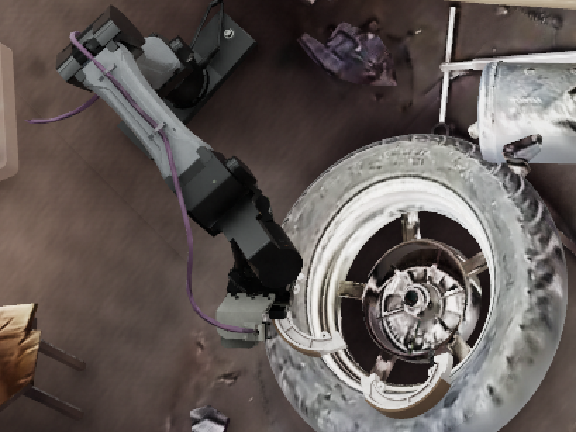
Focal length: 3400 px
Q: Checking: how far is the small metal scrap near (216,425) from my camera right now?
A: 4.34m.
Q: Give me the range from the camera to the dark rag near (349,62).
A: 4.41m.
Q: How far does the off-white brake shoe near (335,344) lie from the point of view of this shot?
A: 4.18m.
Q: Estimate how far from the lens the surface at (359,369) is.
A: 4.23m.
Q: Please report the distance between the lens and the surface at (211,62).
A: 4.49m.
